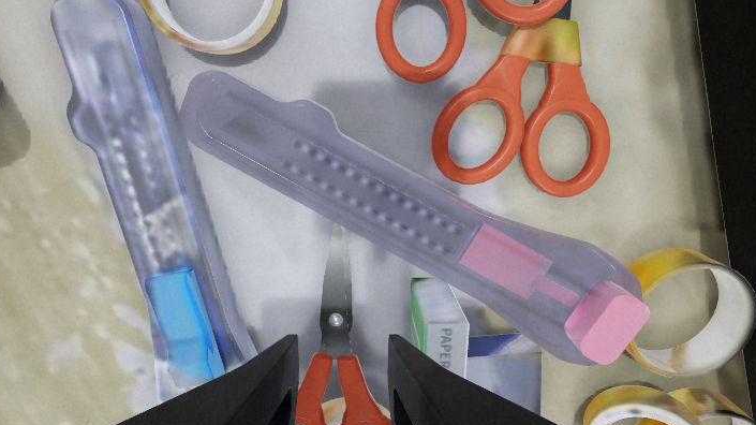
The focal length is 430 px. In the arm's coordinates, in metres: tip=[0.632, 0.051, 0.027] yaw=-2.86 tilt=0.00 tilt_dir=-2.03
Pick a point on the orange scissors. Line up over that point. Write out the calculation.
Orange scissors: at (337, 317)
Going straight down, the gripper lands at: (344, 321)
Error right in the image ≈ -0.002 m
Error up in the image ≈ 0.002 m
Image right, in the arm's axes = (cos(yaw), sin(yaw)) = (cos(-2.86), sin(-2.86)) = (-0.961, -0.278)
Image up, in the arm's axes = (-sin(yaw), cos(yaw)) = (0.278, -0.961)
Move = error right × image right + error up × image up = -0.002 × (-0.961, -0.278) + 0.002 × (0.278, -0.961) = (0.002, -0.001) m
Target = tip + move = (0.632, 0.051) + (0.002, -0.001) = (0.634, 0.050) m
Length of the move = √(0.002² + (-0.001)²) = 0.002 m
Lined up before moving (within 0.02 m)? 0.002 < 0.02, so yes
